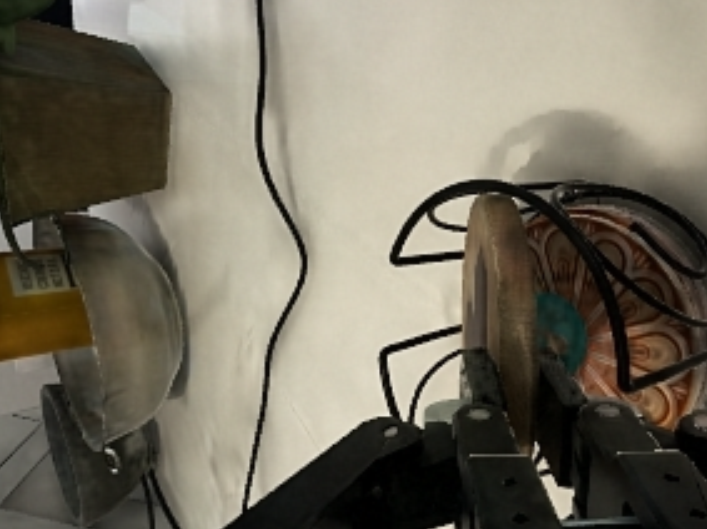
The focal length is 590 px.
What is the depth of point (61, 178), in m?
0.54
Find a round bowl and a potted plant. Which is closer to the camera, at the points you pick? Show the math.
Round bowl: at (118, 320), depth ≈ 57.8 cm
Potted plant: at (26, 86), depth ≈ 47.5 cm
Depths: 47.5 < 57.8
Closer to the camera: potted plant
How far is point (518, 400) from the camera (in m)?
0.15
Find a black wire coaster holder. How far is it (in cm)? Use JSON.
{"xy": [628, 385], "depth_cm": 15.5}
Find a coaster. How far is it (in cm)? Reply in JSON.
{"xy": [500, 318], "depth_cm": 14.8}
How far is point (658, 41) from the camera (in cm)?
21.4
